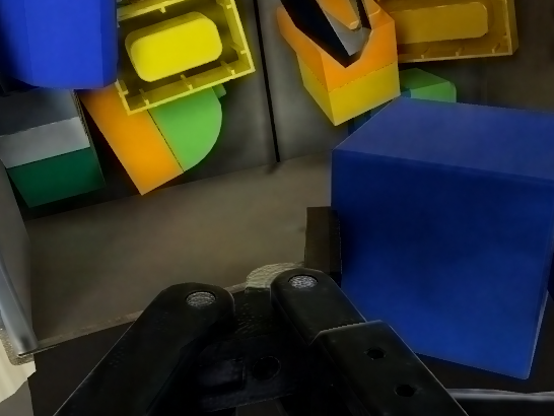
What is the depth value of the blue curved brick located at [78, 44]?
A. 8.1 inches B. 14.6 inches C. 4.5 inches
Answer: A. 8.1 inches
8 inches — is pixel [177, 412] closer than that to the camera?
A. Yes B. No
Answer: A. Yes
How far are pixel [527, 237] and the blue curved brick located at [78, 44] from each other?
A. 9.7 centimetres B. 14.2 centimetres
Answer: B. 14.2 centimetres
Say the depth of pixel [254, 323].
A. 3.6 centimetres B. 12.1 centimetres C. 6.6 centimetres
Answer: B. 12.1 centimetres
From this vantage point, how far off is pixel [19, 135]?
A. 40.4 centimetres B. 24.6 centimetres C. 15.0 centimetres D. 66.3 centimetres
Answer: B. 24.6 centimetres
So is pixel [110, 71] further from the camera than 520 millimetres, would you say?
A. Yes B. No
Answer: B. No
